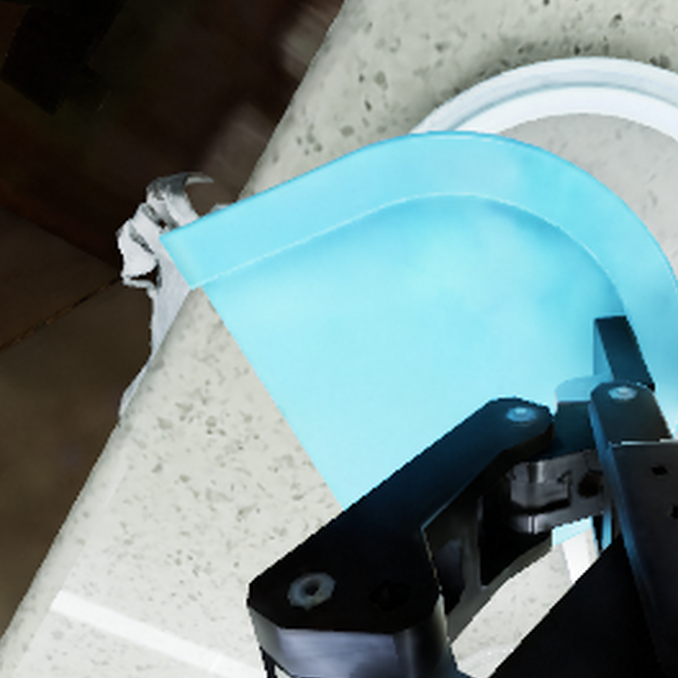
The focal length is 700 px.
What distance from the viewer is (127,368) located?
88.5 centimetres

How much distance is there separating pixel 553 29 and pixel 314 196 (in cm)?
14.8

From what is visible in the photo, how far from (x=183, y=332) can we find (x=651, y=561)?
0.817 feet

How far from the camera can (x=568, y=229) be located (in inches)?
5.44

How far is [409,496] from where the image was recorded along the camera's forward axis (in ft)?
0.322

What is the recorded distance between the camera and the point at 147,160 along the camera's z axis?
45.51 inches

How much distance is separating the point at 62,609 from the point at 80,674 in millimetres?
38

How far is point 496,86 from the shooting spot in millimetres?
244

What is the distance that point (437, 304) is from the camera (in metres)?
0.163

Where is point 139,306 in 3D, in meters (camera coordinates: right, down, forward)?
(-0.243, -0.041, 1.034)

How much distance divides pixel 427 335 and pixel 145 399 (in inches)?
7.00

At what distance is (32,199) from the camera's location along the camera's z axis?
1.200 meters

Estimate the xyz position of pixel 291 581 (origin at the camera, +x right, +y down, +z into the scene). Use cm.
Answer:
(-0.4, 2.9, 8.7)

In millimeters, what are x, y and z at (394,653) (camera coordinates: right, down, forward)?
(7, 35, 77)

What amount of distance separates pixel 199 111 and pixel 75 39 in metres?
0.176

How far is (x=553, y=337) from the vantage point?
15.9cm

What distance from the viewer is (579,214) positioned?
13.7 cm
